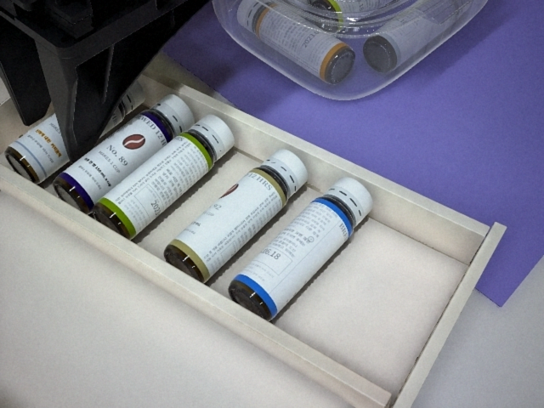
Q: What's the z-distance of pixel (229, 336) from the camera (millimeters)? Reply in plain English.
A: Looking through the camera, pixel (229, 336) is about 275 millimeters away.
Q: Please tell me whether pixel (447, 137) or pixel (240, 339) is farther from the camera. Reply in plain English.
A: Looking at pixel (447, 137) and pixel (240, 339), the one further back is pixel (447, 137).
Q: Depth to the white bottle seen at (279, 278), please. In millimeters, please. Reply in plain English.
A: The distance from the camera to the white bottle seen at (279, 278) comes out to 264 millimeters.
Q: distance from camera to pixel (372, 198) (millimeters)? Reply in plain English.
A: Pixel (372, 198) has a depth from the camera of 298 millimeters.
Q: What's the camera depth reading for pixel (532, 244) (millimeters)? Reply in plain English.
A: The estimated depth of pixel (532, 244) from the camera is 298 millimeters.
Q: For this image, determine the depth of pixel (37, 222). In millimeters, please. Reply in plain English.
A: From the viewpoint of this photo, pixel (37, 222) is 316 millimeters away.
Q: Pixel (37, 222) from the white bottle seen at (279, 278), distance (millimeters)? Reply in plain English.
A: A straight line from pixel (37, 222) to the white bottle seen at (279, 278) would be 132 millimeters long.
